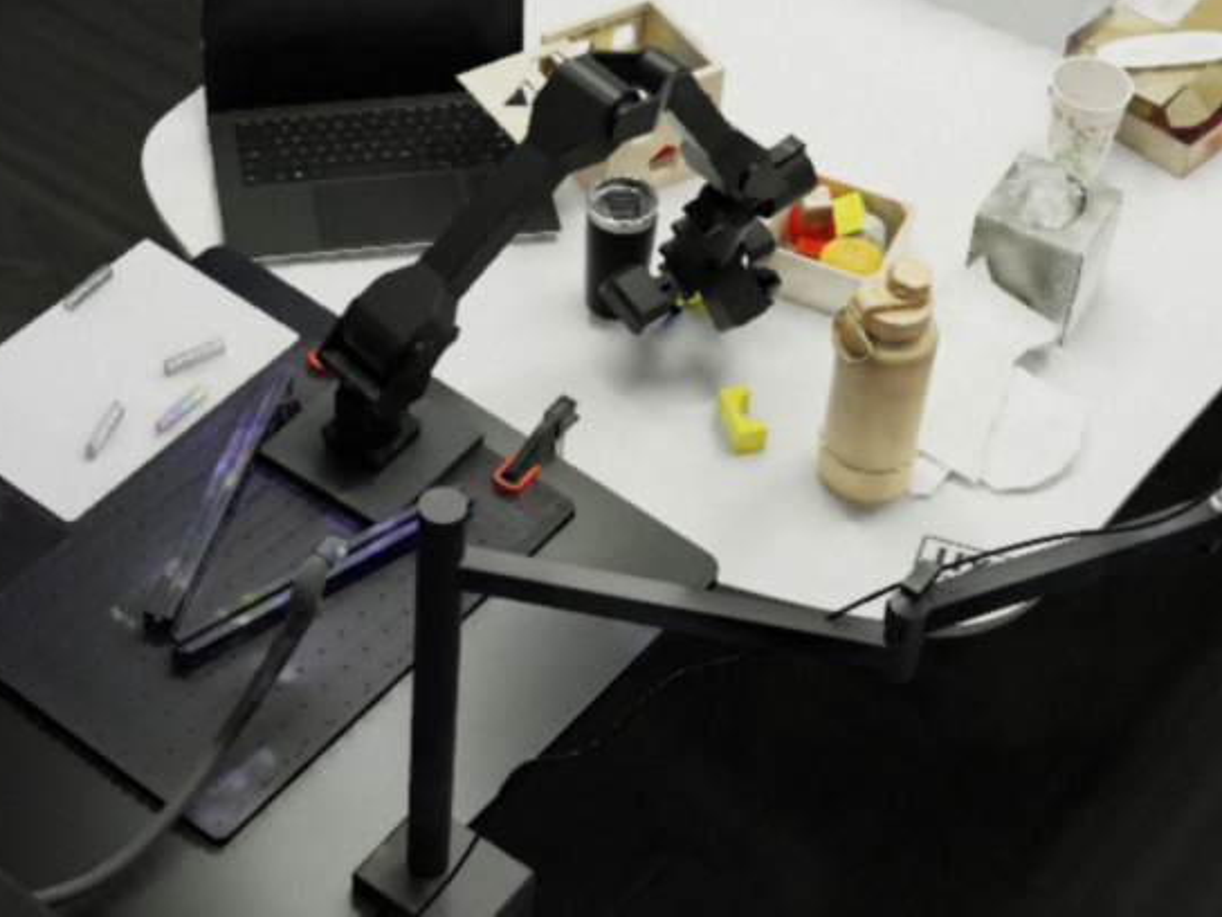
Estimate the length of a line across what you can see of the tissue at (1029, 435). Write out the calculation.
Physical span ≈ 8.2 cm
Opposite edges: (992, 421), (1073, 452)
Span in the image = sqrt((1073 - 992)^2 + (452 - 421)^2) = 87 px
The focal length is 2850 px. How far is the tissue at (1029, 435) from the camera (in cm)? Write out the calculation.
Depth = focal length * physical span / span in the image = 2850 * 8.2 / 87 = 268.6 cm
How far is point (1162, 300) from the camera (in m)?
2.91
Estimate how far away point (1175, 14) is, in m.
3.11
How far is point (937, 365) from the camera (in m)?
2.77
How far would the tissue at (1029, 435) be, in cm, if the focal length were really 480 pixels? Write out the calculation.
Depth = focal length * physical span / span in the image = 480 * 8.2 / 87 = 45.2 cm
